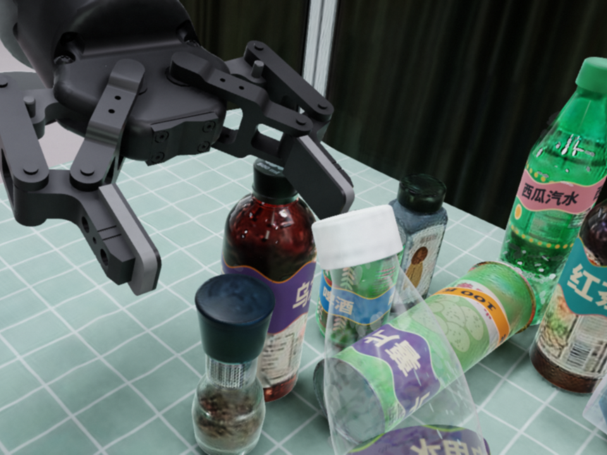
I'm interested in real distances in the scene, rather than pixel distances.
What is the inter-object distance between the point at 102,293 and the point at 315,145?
13.46 inches

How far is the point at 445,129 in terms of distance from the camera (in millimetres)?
980

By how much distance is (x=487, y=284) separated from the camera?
514 millimetres

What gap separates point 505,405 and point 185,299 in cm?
28.0

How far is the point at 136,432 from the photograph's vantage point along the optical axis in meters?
0.431

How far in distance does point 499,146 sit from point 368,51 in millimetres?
249

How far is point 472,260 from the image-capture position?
65.7 centimetres

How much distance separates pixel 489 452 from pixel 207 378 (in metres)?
0.215

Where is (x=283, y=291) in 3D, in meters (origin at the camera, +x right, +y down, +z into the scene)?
(-0.013, 0.042, 0.407)

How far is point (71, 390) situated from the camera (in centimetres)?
45.4

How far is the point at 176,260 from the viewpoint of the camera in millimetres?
598

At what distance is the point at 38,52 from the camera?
10.61 inches

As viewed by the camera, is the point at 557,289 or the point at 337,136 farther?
the point at 337,136

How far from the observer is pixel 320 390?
1.494ft

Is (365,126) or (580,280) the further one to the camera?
(365,126)

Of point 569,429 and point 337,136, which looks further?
point 337,136

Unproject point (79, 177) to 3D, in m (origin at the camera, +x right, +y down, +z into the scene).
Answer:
(-0.080, -0.018, 0.221)

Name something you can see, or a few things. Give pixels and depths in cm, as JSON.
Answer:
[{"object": "dark bottle", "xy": [597, 263], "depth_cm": 45.6}]
